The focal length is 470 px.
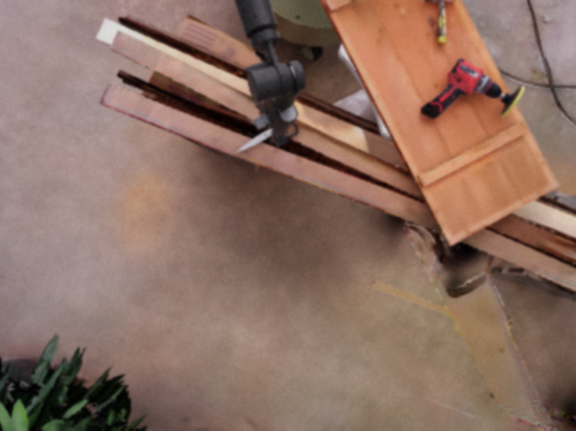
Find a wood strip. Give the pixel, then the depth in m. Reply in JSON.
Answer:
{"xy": [128, 24], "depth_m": 1.425}

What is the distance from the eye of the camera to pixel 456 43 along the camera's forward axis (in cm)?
133.1

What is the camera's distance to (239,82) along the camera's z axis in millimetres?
1432

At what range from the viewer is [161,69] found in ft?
4.23

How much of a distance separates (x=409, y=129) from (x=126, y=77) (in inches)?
31.70

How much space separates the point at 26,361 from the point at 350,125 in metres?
1.48

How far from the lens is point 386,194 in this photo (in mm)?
1338

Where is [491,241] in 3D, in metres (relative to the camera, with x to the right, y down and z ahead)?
(0.590, 0.076, 1.348)

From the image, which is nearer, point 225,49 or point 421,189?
point 421,189

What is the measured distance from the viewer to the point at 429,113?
126.9 cm

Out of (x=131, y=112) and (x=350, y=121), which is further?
(x=350, y=121)

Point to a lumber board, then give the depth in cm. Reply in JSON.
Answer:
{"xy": [235, 103], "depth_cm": 130.7}

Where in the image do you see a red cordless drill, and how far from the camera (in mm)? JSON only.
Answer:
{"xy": [457, 81], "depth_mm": 1276}

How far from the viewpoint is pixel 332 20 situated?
1308mm

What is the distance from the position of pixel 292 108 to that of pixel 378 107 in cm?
33.7

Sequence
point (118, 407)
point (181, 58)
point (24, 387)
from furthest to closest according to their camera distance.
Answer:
point (181, 58) > point (118, 407) > point (24, 387)

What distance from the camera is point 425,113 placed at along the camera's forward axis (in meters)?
1.28

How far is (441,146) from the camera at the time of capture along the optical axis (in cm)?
130.5

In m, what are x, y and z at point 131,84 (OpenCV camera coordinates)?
(-0.445, -0.375, 1.362)

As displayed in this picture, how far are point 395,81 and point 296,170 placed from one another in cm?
37.3
